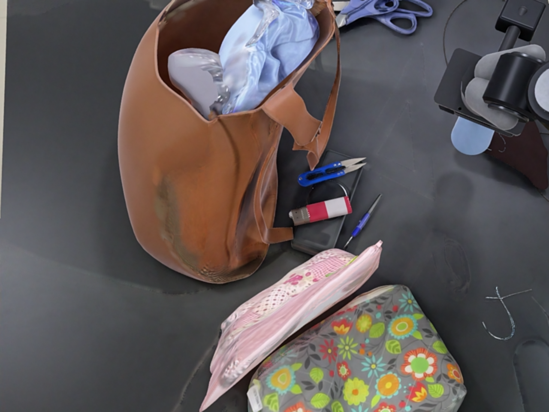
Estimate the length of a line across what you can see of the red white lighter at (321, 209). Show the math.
Real size ≈ 8.1 cm
Edge pixels: (289, 217), (350, 204)
Apparent size = √((350 − 289)² + (217 − 204)²) = 62 px
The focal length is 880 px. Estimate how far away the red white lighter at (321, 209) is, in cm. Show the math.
Distance = focal length × real size / apparent size = 880 × 8.1 / 62 = 115.0 cm
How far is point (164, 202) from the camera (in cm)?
105.4
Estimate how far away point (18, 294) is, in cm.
118.5
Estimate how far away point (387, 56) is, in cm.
128.3
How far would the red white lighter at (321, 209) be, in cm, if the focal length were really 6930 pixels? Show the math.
Distance = focal length × real size / apparent size = 6930 × 8.1 / 62 = 905.4 cm
